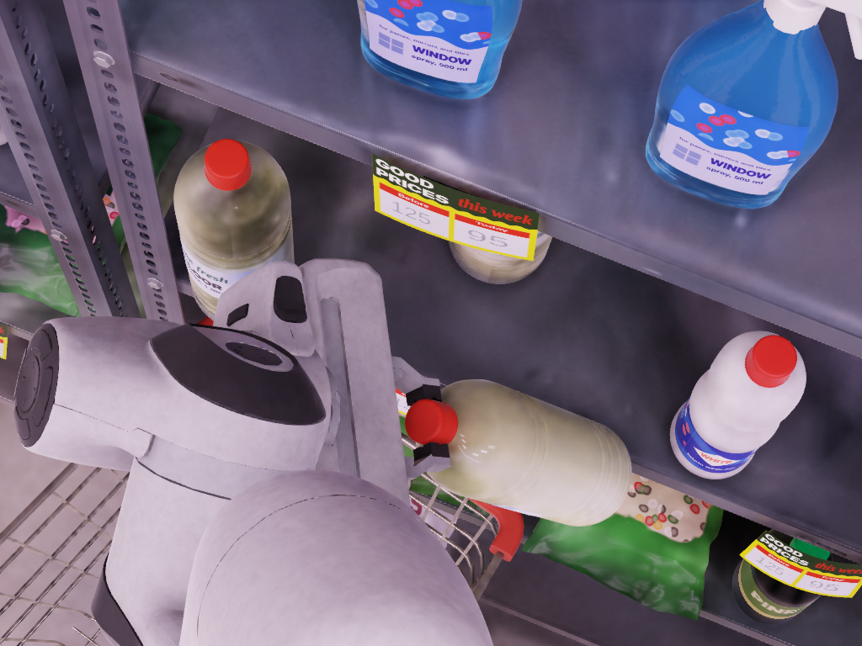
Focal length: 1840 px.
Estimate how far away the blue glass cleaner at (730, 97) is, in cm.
95.2
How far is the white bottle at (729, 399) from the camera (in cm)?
128.6
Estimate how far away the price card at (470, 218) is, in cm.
107.4
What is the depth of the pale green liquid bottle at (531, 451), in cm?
127.5
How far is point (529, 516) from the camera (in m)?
1.78
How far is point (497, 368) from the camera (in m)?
1.42
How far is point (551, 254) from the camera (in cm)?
145.5
